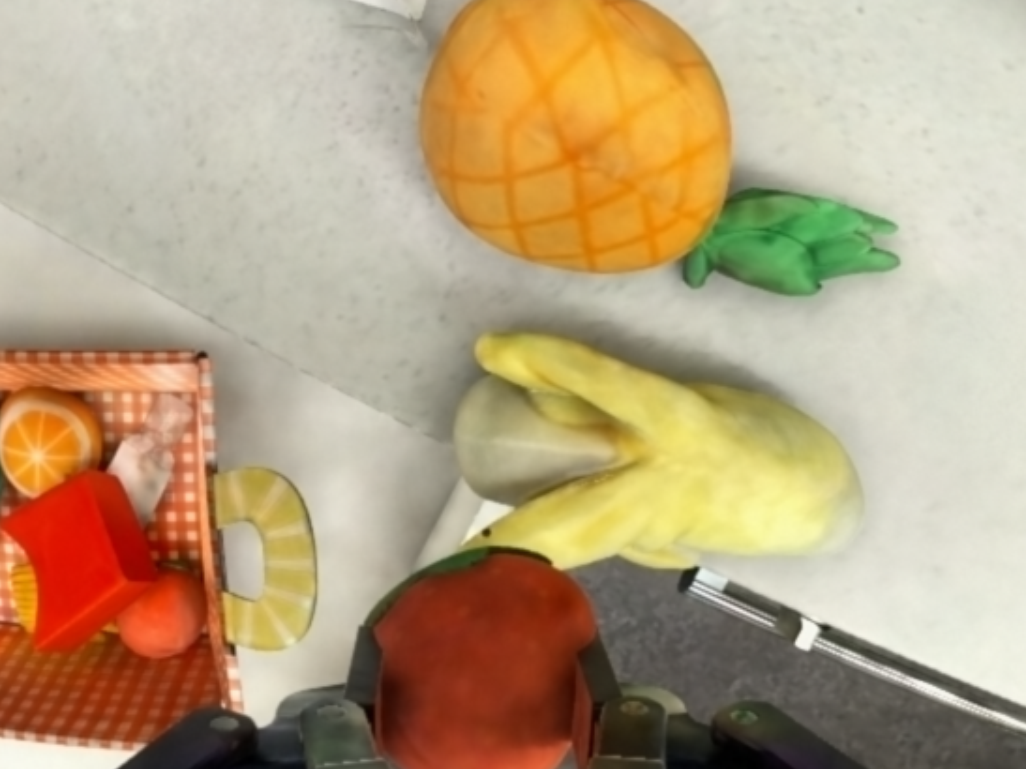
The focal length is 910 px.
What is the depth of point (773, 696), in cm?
118.5
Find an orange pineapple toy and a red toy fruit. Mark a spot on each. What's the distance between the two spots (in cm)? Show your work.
Orange pineapple toy: at (550, 147), depth ~ 23.2 cm
Red toy fruit: at (475, 634), depth ~ 17.0 cm
Difference in the image plane ~ 10.6 cm
Depth difference = 23.2 - 17.0 = 6.2 cm
Total distance = sqrt(difference in the image plane**2 + depth difference**2) = sqrt(10.6**2 + 6.2**2) = 12.3 cm
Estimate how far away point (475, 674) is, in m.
0.165
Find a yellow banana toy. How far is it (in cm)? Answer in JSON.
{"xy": [608, 424], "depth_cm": 26.4}
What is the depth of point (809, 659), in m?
1.191
